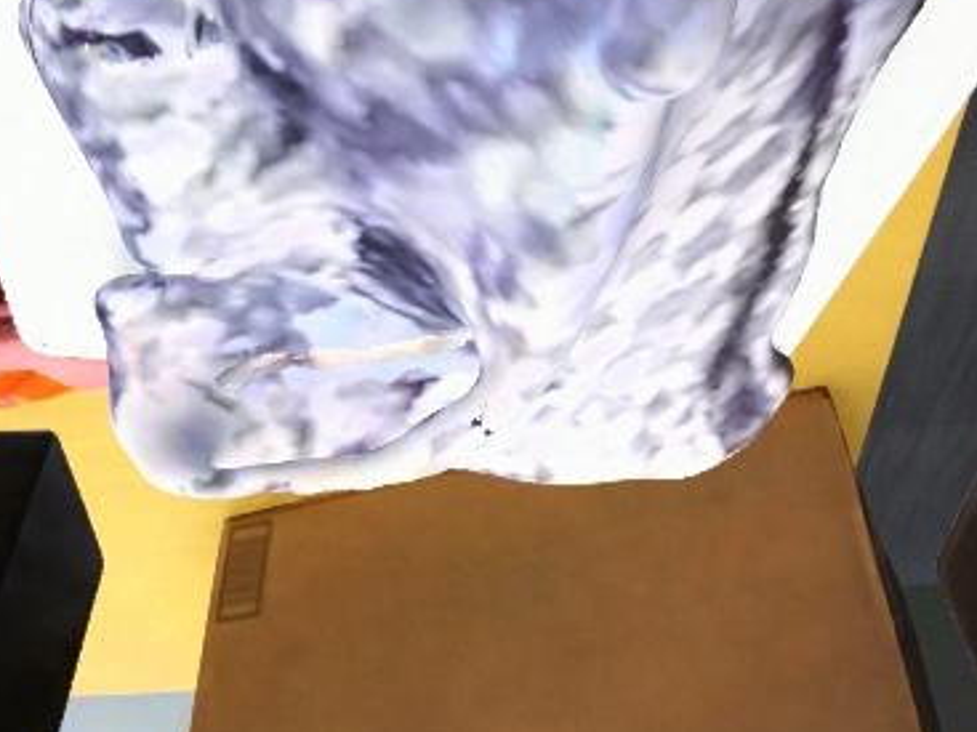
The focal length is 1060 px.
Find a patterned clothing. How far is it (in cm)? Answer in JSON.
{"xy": [339, 169], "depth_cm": 23.7}
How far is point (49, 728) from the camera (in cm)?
9.5
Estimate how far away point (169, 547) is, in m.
0.884
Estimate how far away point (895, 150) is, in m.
0.295
